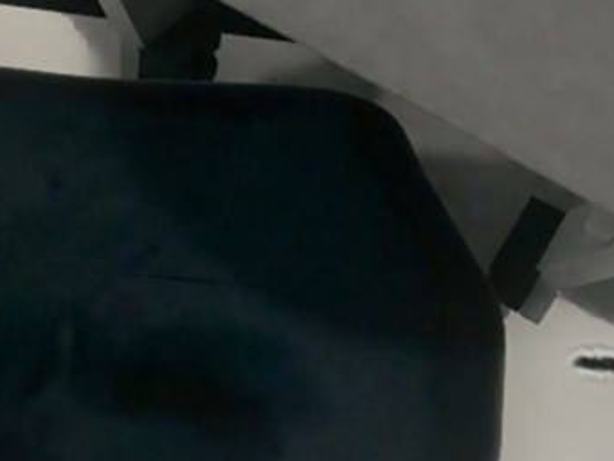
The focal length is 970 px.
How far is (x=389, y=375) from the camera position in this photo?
0.522 ft

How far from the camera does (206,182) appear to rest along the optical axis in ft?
0.568

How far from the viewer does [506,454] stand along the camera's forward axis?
21.2cm

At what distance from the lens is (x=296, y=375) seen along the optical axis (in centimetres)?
15.7

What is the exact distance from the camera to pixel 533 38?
0.470 ft

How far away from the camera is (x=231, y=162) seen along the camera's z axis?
0.175 metres

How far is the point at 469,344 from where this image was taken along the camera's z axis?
0.169m

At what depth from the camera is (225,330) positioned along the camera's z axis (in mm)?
161

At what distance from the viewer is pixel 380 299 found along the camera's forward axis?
0.533 ft
